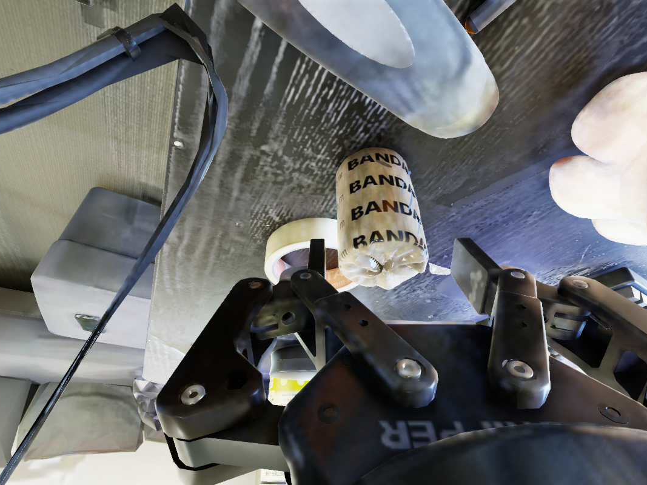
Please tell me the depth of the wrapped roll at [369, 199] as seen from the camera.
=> ~0.174 m
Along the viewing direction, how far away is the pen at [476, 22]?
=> ~0.140 m
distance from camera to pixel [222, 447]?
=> ~0.072 m
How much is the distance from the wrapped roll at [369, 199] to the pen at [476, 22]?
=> ~0.092 m
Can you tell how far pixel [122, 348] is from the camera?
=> ~1.582 m
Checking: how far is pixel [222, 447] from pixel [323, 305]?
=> ~0.043 m
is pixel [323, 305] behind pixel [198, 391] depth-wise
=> Yep
